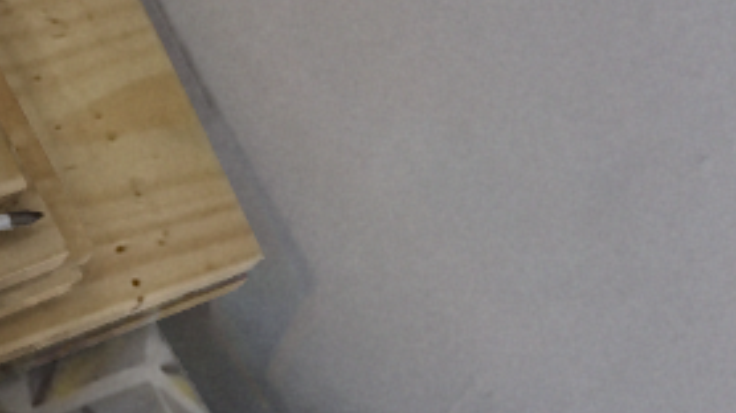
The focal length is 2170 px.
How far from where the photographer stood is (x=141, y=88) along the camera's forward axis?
0.842 metres

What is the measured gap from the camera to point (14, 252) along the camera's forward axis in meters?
0.734

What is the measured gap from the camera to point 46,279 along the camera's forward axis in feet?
2.551

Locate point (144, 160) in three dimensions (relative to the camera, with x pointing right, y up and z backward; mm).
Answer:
(-85, 18, -830)

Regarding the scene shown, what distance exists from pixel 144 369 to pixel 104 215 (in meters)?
0.061

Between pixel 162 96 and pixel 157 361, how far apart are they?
0.103 m

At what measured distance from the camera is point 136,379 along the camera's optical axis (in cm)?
82.1

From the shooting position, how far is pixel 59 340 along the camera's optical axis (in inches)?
31.36

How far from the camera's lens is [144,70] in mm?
846

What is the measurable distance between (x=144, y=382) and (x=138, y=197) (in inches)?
2.75

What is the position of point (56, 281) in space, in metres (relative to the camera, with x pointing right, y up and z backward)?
(-0.111, -0.027, -0.779)

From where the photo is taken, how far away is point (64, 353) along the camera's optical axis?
0.806 metres

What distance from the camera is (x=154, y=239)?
81.8 cm
